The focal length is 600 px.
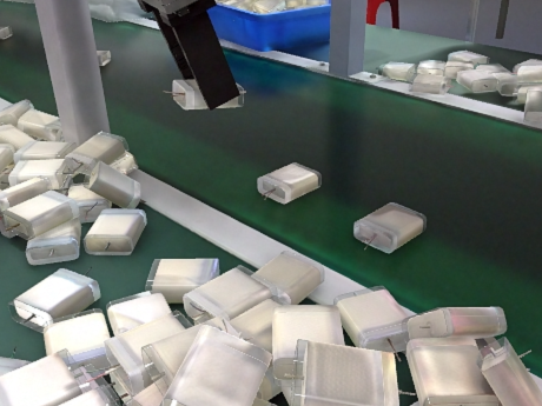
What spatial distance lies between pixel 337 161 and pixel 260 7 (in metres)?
0.53

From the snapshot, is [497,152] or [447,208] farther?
[497,152]

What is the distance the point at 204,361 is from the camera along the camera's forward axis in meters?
0.30

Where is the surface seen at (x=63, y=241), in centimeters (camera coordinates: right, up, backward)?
(-17.4, -3.3, -50.3)

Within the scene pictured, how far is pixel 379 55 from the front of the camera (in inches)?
41.72

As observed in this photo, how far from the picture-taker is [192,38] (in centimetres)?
47.0

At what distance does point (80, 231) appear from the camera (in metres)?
0.54

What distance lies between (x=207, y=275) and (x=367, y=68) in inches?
25.08

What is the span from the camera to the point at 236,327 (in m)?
0.37

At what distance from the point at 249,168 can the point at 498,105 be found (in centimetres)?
38.3

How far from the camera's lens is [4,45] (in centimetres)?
119.0

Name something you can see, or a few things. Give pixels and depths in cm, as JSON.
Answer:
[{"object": "translucent rectangular block", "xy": [190, 95], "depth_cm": 49.9}]

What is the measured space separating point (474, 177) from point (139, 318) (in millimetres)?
391

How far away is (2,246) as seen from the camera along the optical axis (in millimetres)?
534

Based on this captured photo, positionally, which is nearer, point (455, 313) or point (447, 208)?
point (455, 313)

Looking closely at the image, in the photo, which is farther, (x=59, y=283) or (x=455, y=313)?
(x=59, y=283)

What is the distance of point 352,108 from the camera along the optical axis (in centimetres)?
82.6

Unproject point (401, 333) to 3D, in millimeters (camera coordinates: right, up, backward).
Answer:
(87, -88, -400)
